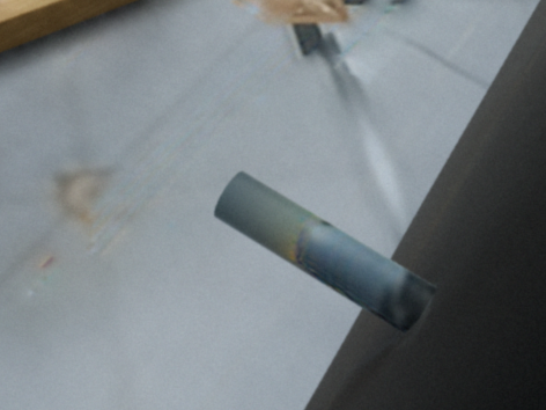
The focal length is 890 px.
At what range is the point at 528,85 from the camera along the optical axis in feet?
1.426

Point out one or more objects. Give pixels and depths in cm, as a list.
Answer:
- grey pipe stub (319, 239): 33.1 cm

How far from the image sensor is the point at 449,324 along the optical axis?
273mm

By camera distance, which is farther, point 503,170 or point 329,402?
point 329,402

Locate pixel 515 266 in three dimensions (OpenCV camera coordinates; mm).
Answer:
(69, 18, 248)

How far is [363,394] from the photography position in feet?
1.066

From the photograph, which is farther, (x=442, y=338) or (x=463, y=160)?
(x=463, y=160)

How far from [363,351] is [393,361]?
0.077 metres

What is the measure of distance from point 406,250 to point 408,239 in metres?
0.026

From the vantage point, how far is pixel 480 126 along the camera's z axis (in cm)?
51.0

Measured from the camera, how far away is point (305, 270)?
0.337 meters

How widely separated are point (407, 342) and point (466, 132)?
0.290 metres

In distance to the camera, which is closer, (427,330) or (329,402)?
(427,330)

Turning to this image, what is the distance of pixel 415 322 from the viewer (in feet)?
1.057

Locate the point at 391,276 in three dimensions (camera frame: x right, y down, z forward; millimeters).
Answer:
(44, 26, 326)

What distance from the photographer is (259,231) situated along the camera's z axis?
337 millimetres

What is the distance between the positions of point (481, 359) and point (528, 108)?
0.670 feet

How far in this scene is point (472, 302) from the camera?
0.265 m
